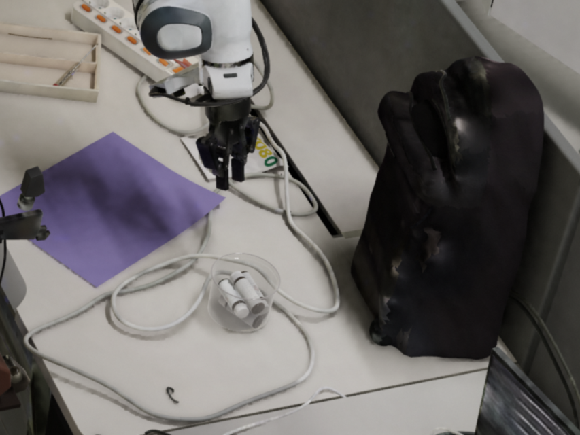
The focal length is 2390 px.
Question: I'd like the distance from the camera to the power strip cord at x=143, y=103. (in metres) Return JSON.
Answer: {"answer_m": 4.23}

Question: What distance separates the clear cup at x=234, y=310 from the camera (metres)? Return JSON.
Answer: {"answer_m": 3.78}

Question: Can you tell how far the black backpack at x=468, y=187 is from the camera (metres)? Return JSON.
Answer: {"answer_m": 3.65}

